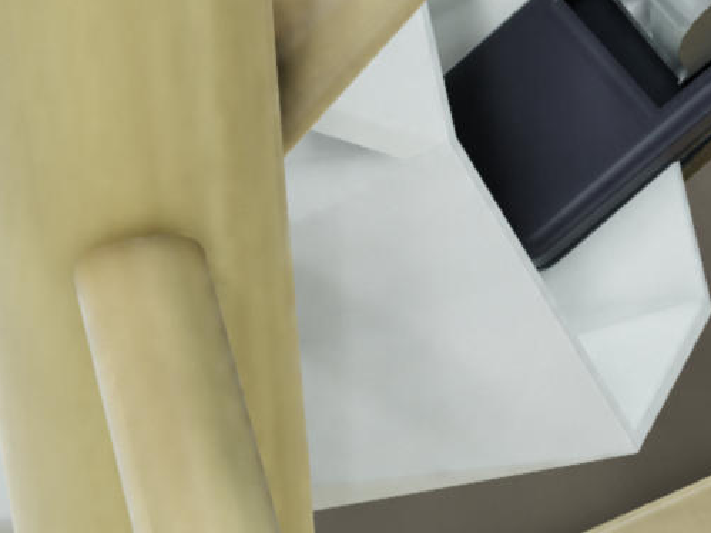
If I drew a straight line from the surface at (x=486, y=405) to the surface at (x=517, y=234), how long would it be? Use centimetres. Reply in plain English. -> Somewhere around 4.8 cm.
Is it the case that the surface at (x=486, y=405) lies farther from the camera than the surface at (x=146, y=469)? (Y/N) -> Y
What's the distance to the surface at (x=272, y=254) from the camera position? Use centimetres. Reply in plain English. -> Approximately 43.3 cm.
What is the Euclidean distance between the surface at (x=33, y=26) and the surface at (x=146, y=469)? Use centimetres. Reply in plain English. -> Roughly 3.1 cm in a straight line.
